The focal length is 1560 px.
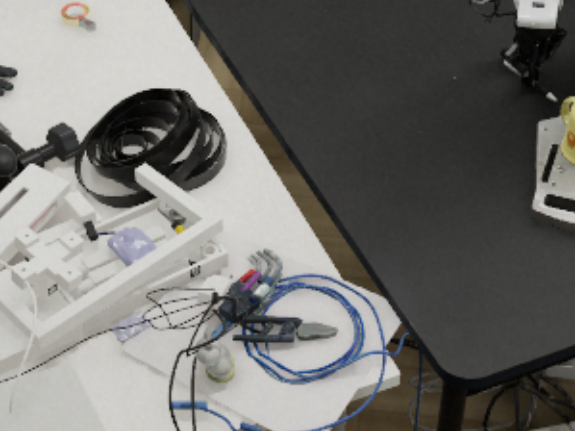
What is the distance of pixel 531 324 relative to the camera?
7.742ft

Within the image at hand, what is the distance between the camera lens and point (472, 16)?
289.6 cm

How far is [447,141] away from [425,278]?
1.052ft

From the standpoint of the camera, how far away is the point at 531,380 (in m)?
3.228

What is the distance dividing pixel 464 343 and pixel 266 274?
1.085ft

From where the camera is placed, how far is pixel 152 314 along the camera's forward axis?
2386 mm

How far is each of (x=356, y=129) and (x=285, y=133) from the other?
0.399 ft

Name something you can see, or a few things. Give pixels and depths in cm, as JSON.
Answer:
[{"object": "pliers", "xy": [320, 329], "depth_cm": 236.0}, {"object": "black strap roll", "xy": [139, 104], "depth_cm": 265.7}]

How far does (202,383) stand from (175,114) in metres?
0.585

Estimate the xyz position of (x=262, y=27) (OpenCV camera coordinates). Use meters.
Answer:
(-0.046, -0.344, 2.865)

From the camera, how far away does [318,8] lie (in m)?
2.908

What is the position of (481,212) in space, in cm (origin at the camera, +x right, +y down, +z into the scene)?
(31.2, -0.5, 252.8)

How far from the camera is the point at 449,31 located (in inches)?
112.69

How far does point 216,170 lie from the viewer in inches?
102.66

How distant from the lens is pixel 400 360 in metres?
3.267
